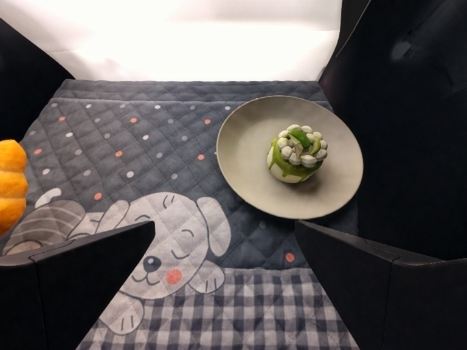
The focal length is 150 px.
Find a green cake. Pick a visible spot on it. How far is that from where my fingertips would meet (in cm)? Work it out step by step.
Where the fingertips would meet: at (225, 230), depth: about 9.1 cm
Green cake: at (295, 143), depth: about 15.9 cm
Forward = object depth - fingertip depth = 15.9 - 9.1 = 6.8 cm
Right of the fingertips: about 7.3 cm
Down from the fingertips: about -6.9 cm
Distance = sqrt(forward^2 + right^2 + down^2) = sqrt(6.8^2 + 7.3^2 + (-6.9)^2) = 12.1 cm
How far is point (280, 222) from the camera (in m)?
0.187
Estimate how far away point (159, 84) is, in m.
0.294
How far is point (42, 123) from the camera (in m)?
0.255
